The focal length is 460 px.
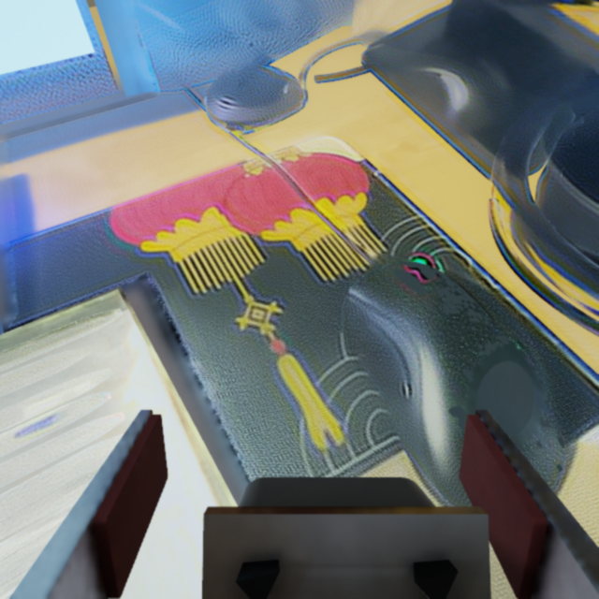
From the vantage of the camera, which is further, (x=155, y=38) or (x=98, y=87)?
(x=155, y=38)

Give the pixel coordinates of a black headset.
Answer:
[571,261]

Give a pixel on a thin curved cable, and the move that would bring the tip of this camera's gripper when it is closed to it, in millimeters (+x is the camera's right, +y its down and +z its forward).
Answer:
(313, 57), offset (7, -254, 253)

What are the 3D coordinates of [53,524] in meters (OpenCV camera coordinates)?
(-0.092, 0.085, 0.172)

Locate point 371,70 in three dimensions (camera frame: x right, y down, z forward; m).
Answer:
(0.061, -0.195, 0.388)

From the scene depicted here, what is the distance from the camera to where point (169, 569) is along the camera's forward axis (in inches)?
6.80

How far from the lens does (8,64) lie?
0.27m

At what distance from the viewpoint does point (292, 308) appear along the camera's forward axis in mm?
245

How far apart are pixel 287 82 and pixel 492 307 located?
9.62 inches

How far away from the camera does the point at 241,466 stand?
7.74 inches

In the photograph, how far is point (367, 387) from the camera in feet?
0.71

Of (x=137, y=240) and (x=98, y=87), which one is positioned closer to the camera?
(x=137, y=240)

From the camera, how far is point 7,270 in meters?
0.26

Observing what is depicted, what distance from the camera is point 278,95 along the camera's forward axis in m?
0.35

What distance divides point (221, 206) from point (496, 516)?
0.23 meters

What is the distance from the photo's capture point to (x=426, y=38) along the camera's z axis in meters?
0.35

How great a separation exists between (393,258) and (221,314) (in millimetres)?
104

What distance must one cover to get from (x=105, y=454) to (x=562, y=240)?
0.25 metres

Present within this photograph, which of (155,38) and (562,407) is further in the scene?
(155,38)
